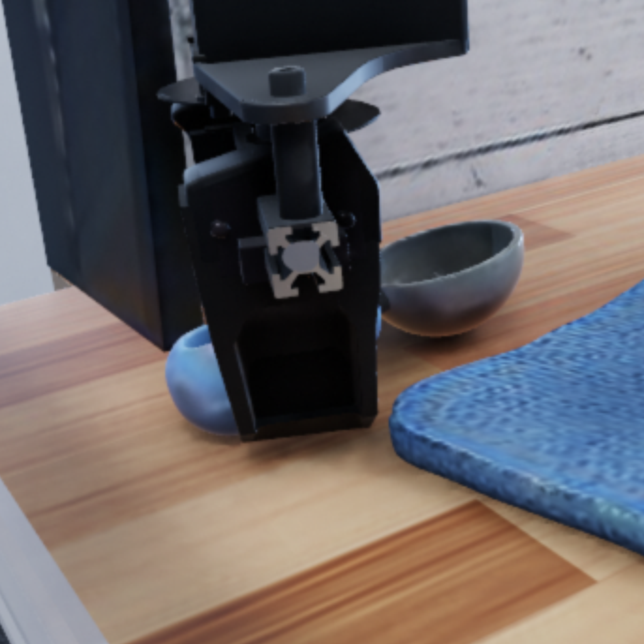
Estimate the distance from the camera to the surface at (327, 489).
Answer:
Estimated at 199 millimeters.
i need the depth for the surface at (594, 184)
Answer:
That's 351 millimeters.
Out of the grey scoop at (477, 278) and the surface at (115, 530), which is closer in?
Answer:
The surface at (115, 530), by the look of it.
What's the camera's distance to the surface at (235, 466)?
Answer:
I'd estimate 210 millimeters.
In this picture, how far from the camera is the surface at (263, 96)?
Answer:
I'd estimate 163 millimeters.
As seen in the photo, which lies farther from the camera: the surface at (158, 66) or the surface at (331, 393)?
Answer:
I'd go with the surface at (158, 66).
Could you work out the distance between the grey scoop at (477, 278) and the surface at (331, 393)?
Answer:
I'd say 45 millimeters.
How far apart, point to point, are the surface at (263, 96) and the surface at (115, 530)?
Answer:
That's roughly 77 millimeters.
